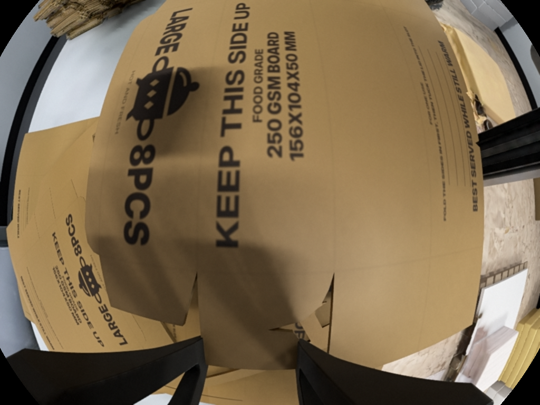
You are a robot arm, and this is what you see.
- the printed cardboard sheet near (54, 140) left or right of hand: left
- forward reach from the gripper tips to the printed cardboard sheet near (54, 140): 7.1 cm
